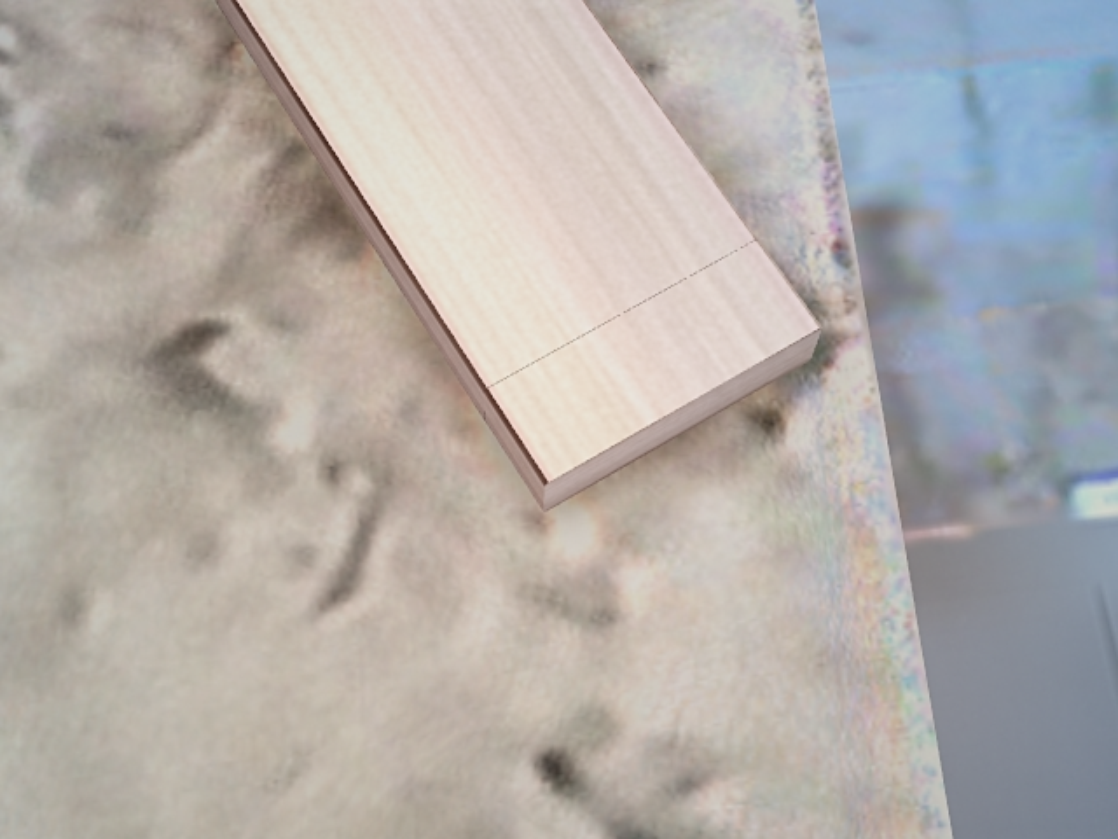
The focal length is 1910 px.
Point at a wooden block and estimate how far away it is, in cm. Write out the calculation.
Location: (600, 373)
Edge pixels: (506, 455), (794, 291)
Size in pixels = sqrt((794 - 506)^2 + (455 - 291)^2) = 331 px
Actual size ≈ 7.5 cm
Depth = focal length * actual size / size in pixels = 1910 * 7.5 / 331 = 43.3 cm
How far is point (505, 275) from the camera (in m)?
0.43
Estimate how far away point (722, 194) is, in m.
0.44
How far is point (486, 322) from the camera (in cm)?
42.4
